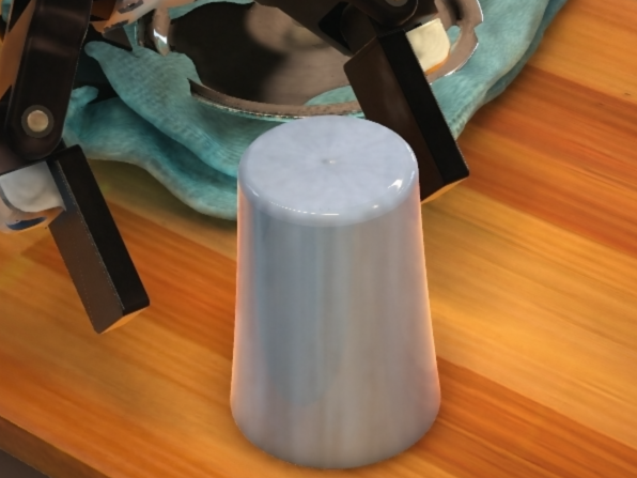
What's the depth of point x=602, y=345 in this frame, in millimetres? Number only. 492
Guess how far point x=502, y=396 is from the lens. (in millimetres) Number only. 479
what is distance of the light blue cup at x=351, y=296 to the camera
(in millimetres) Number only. 436
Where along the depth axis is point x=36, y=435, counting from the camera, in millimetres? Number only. 473
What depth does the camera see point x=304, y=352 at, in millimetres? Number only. 445
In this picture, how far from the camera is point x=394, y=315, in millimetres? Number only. 444
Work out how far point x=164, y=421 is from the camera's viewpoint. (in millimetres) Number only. 476
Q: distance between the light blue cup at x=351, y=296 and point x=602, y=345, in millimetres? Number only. 84
